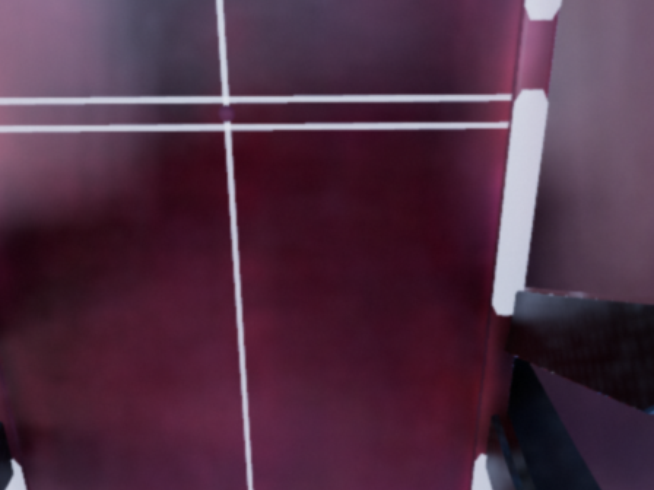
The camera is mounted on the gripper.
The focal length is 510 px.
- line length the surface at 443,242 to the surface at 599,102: 7.2 centimetres
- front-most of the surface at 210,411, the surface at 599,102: The surface at 210,411
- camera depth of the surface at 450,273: 6.7 centimetres
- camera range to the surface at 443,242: 6.5 centimetres
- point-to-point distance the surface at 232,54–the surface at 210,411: 4.9 centimetres
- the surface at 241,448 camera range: 7.6 centimetres
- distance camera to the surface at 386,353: 7.1 centimetres
